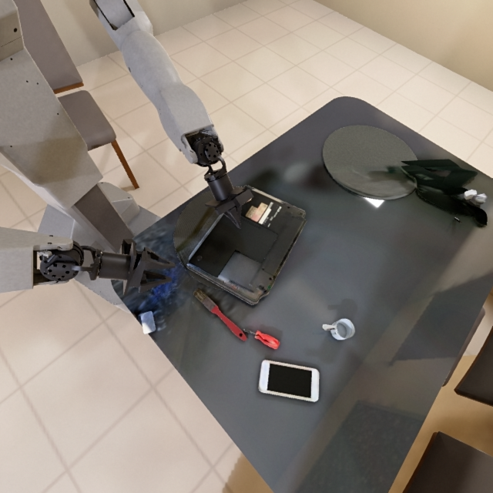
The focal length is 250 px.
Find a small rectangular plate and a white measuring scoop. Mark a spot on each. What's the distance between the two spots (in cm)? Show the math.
Small rectangular plate: pixel (146, 317), depth ~ 67.6 cm
White measuring scoop: pixel (348, 331), depth ~ 68.5 cm
Gap in the image plane ~ 54.2 cm
Depth gap = 68.5 - 67.6 = 0.9 cm
Straight-line distance = sqrt(gap in the image plane**2 + depth gap**2) = sqrt(54.2**2 + 0.9**2) = 54.2 cm
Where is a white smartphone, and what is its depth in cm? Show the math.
Position in the image: (276, 373)
Edges: (259, 375), (318, 386)
Size in the image = sqrt((318 - 259)**2 + (386 - 375)**2) = 60 px
Actual size ~ 14.8 cm
Depth = focal length * actual size / size in the image = 250 * 14.8 / 60 = 61.7 cm
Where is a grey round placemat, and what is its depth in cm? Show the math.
Position in the image: (369, 166)
Edges: (324, 162), (403, 162)
Size in the image = 403 - 324 = 79 px
Actual size ~ 31.7 cm
Depth = focal length * actual size / size in the image = 250 * 31.7 / 79 = 100.3 cm
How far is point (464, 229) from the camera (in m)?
0.872
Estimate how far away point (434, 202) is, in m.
0.908
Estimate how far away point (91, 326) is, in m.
1.380
